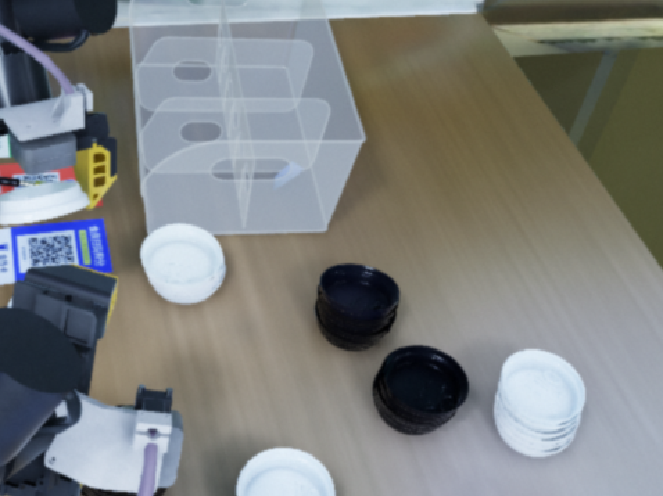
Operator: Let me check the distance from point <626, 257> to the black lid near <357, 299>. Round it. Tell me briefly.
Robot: It comes to 38 centimeters.
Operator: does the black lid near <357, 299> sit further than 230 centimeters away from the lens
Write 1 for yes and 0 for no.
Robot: 0
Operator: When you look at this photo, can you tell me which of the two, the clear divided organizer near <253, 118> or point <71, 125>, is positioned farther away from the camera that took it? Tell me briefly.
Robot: The more distant is the clear divided organizer near <253, 118>.
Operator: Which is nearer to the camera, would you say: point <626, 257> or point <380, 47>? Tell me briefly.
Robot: Point <626, 257>, I think.
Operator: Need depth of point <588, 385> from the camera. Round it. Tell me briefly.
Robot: 101 centimeters or so.
